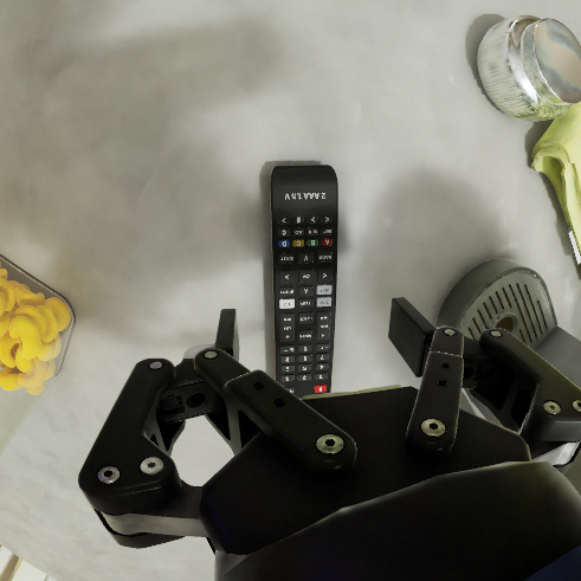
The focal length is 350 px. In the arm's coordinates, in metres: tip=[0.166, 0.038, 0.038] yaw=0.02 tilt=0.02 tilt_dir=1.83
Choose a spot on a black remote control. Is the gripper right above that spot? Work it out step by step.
Black remote control: at (295, 348)
Spot straight below the gripper: (301, 280)
Error right in the picture: about -0.005 m
Error up in the picture: about -0.050 m
Picture right, in the arm's axes = (cos(yaw), sin(yaw)) = (cos(0.02), sin(0.02)) = (1.000, 0.020)
Picture up, in the arm's axes = (-sin(yaw), cos(yaw)) = (-0.020, 1.000)
Move = error right * picture right + error up * picture up = -0.005 * (1.000, 0.020) + (-0.050) * (-0.020, 1.000) = (-0.004, -0.050) m
New position = tip + move = (0.166, 0.038) + (-0.004, -0.050) = (0.162, -0.012) m
Distance to move = sqrt((-0.004)^2 + (-0.050)^2) = 0.050 m
Lined up (within 0.02 m)? 0.050 >= 0.02, so no
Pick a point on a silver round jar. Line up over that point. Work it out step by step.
Silver round jar: at (498, 72)
Spot straight below the gripper: (301, 280)
Error right in the picture: about 0.145 m
Error up in the picture: about 0.142 m
Picture right, in the arm's axes = (cos(yaw), sin(yaw)) = (cos(0.02), sin(0.02)) = (1.000, 0.020)
Picture up, in the arm's axes = (-sin(yaw), cos(yaw)) = (-0.020, 1.000)
Move = error right * picture right + error up * picture up = 0.145 * (1.000, 0.020) + 0.142 * (-0.020, 1.000) = (0.142, 0.145) m
New position = tip + move = (0.166, 0.038) + (0.142, 0.145) = (0.308, 0.183) m
Distance to move = sqrt(0.142^2 + 0.145^2) = 0.203 m
Lined up already (within 0.02 m)? 0.203 >= 0.02, so no
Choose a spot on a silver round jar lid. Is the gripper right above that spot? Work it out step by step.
Silver round jar lid: at (544, 52)
Spot straight below the gripper: (301, 280)
Error right in the picture: about 0.163 m
Error up in the picture: about 0.155 m
Picture right, in the arm's axes = (cos(yaw), sin(yaw)) = (cos(0.02), sin(0.02)) = (1.000, 0.020)
Picture up, in the arm's axes = (-sin(yaw), cos(yaw)) = (-0.020, 1.000)
Move = error right * picture right + error up * picture up = 0.163 * (1.000, 0.020) + 0.155 * (-0.020, 1.000) = (0.160, 0.158) m
New position = tip + move = (0.166, 0.038) + (0.160, 0.158) = (0.326, 0.196) m
Distance to move = sqrt(0.160^2 + 0.158^2) = 0.225 m
Lined up (within 0.02 m)? 0.225 >= 0.02, so no
